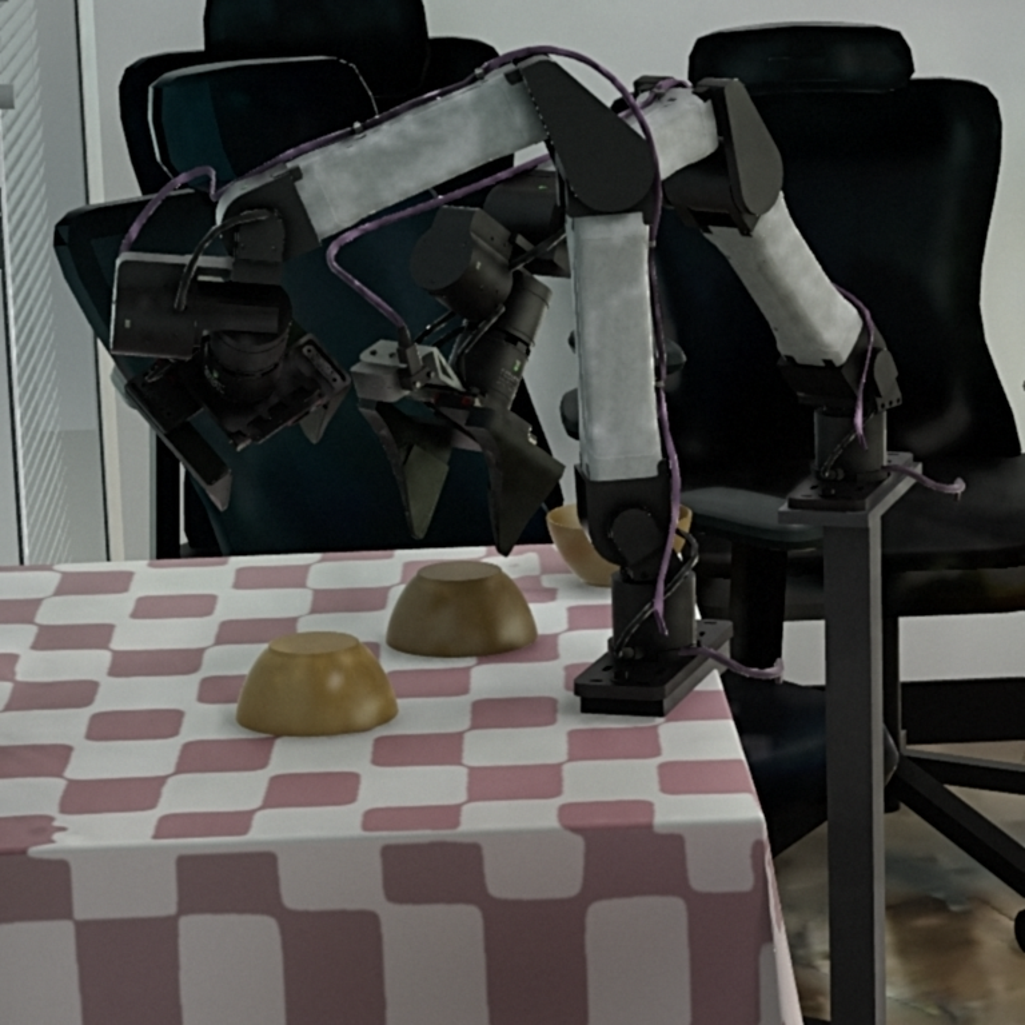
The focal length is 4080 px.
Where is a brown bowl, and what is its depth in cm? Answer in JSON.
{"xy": [457, 606], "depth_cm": 312.1}
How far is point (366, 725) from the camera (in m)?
2.926
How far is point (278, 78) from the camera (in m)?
4.387
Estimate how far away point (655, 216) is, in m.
2.948
